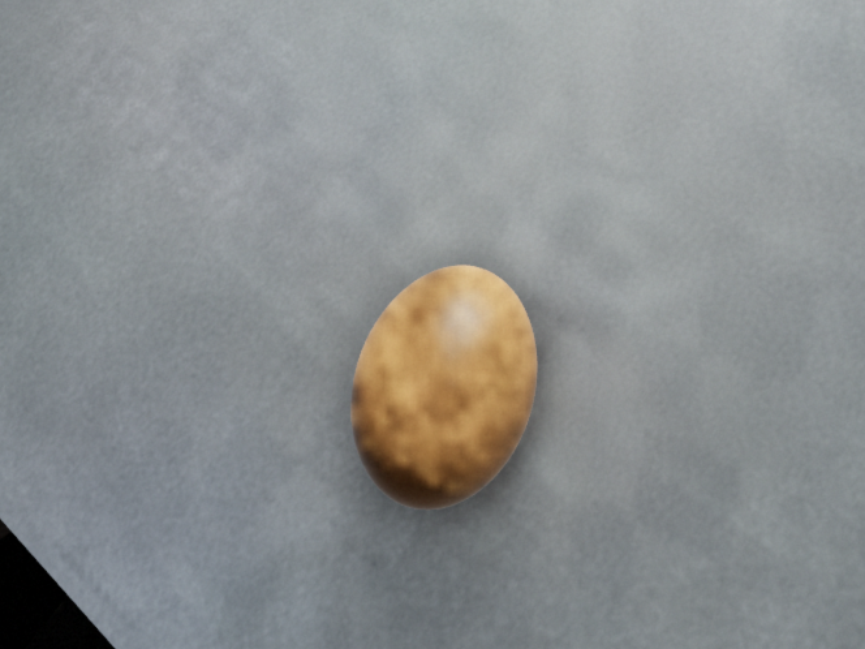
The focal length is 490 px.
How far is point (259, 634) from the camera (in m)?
0.141
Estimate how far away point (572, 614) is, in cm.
13.1
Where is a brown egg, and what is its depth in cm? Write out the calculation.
Position in the image: (443, 415)
Edge pixels: (443, 267), (443, 507)
Size in pixels = 507 - 267 = 240 px
True size ≈ 5.4 cm
Depth = focal length * true size / size in pixels = 490 * 5.4 / 240 = 11.0 cm
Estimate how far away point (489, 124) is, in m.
0.157
